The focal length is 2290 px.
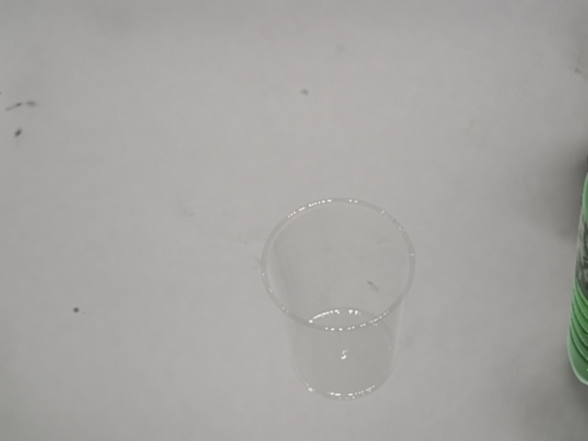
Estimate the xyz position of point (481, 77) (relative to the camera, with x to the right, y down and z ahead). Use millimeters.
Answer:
(102, -78, 1249)

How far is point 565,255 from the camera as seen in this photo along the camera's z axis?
118.9 centimetres

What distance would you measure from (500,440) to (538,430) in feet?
0.066

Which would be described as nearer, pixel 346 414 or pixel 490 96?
pixel 346 414

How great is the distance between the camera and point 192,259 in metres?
1.198

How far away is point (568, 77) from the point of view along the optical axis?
1246 millimetres

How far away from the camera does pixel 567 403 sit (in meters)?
1.144

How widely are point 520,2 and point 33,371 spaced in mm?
343

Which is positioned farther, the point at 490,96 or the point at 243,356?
the point at 490,96

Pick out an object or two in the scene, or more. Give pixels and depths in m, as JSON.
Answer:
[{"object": "transparent cup", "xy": [364, 288], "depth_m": 1.157}]

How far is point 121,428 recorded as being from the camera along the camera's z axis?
1.149 meters

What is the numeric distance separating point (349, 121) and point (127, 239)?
0.137 metres

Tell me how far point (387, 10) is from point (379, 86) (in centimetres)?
5.2

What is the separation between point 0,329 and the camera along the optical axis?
1182 millimetres

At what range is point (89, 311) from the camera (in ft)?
3.888

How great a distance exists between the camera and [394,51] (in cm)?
126.1

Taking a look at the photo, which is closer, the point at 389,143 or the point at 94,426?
the point at 94,426

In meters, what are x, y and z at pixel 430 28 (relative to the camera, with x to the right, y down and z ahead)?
(0.075, -0.106, 1.268)
